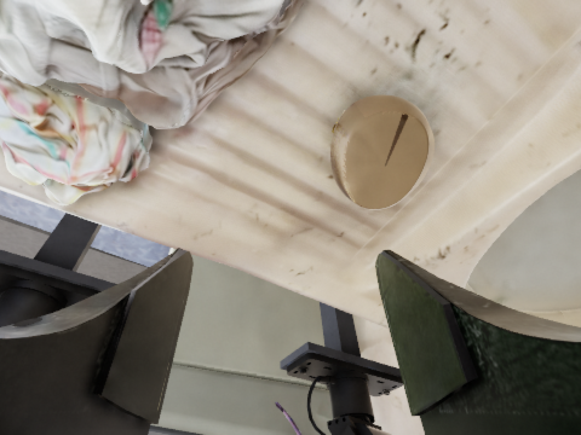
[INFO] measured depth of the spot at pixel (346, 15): 23.8 centimeters
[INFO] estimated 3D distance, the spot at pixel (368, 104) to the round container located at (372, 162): 4.4 centimeters
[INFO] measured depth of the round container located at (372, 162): 25.7 centimeters
